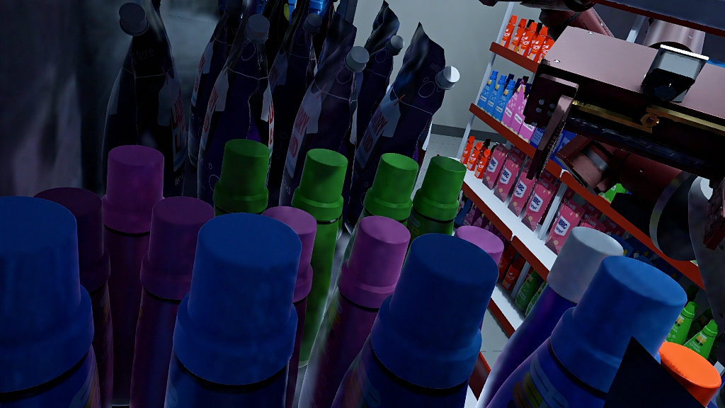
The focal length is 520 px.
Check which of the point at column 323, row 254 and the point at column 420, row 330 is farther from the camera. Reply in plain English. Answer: Comparing the point at column 323, row 254 with the point at column 420, row 330, the object at greater depth is the point at column 323, row 254.
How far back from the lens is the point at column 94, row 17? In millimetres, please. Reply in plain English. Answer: The point at column 94, row 17 is at a depth of 409 mm.
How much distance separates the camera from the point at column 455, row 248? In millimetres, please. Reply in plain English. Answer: In camera coordinates, the point at column 455, row 248 has a depth of 172 mm.
